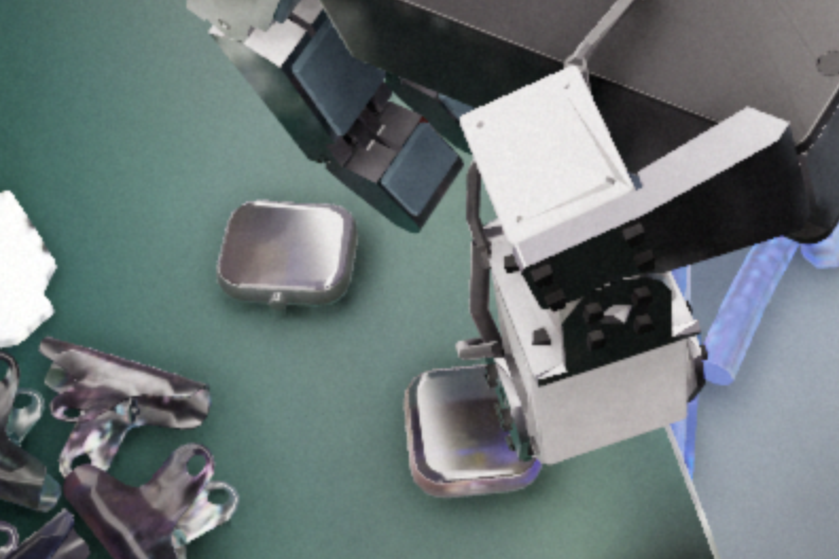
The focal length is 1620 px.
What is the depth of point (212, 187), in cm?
56.0
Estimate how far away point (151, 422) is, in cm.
49.4
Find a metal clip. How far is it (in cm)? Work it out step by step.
Location: (136, 538)
Endpoints: (110, 553), (213, 473)
Size in the image = sqrt((213 - 110)^2 + (553 - 473)^2) = 130 px
Actual size: about 3.7 cm
Depth = focal length * actual size / size in the image = 1620 * 3.7 / 130 = 46.1 cm
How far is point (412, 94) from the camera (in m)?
0.470
